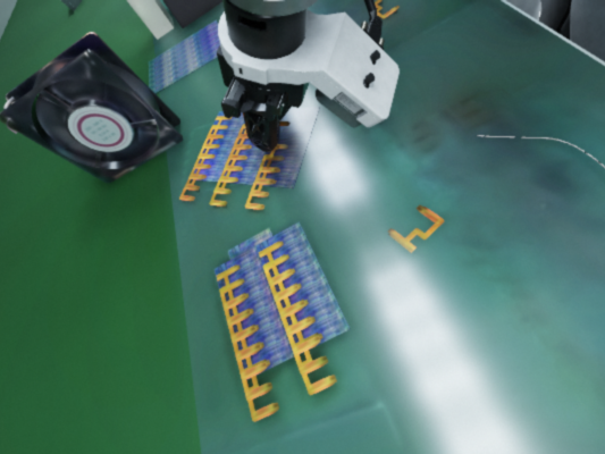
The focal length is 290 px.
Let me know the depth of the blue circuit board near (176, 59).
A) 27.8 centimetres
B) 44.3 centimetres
B
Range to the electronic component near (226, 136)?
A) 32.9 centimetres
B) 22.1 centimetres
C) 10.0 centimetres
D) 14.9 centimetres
A
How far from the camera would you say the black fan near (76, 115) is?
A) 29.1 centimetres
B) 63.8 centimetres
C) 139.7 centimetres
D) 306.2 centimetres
A
